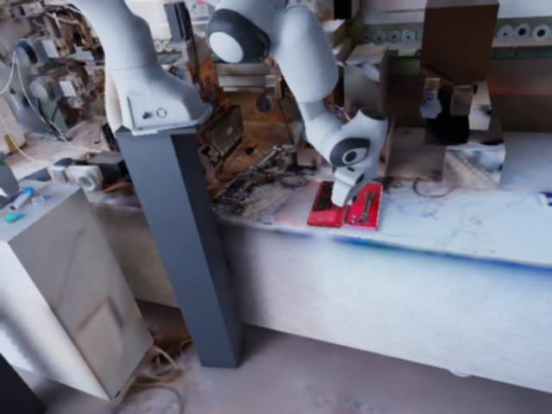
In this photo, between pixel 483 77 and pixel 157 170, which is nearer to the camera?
pixel 157 170

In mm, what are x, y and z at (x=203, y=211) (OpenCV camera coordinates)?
(-210, 14, 1152)

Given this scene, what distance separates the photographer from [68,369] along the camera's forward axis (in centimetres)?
134.9

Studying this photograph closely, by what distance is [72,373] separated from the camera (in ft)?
4.440

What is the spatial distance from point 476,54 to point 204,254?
3.116 ft

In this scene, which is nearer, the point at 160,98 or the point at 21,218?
the point at 160,98

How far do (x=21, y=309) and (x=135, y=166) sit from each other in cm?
60.4

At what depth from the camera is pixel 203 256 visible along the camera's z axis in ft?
3.793

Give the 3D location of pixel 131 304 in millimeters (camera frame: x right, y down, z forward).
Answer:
(-521, 350, 1421)

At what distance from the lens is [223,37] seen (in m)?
0.689

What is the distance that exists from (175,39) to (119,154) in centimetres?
50.7

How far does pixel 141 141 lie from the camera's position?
3.132ft

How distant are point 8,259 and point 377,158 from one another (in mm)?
995

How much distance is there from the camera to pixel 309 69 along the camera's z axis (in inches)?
29.73

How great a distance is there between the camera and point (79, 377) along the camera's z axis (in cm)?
135.3

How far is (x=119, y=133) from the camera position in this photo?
93.2cm
